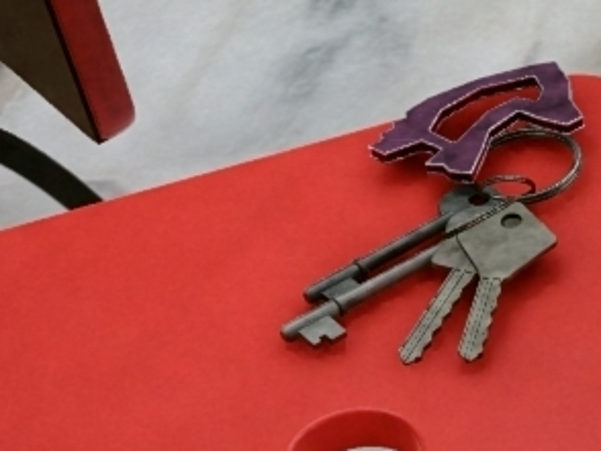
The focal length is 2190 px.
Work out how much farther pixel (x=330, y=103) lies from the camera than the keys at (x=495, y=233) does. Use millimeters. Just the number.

887

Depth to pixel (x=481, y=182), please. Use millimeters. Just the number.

612

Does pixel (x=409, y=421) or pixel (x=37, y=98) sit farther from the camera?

pixel (x=37, y=98)

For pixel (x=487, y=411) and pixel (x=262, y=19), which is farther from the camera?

pixel (x=262, y=19)

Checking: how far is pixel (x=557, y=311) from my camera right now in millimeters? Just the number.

562

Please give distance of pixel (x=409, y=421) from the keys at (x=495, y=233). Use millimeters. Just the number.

66

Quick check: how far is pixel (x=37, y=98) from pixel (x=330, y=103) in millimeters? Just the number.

214

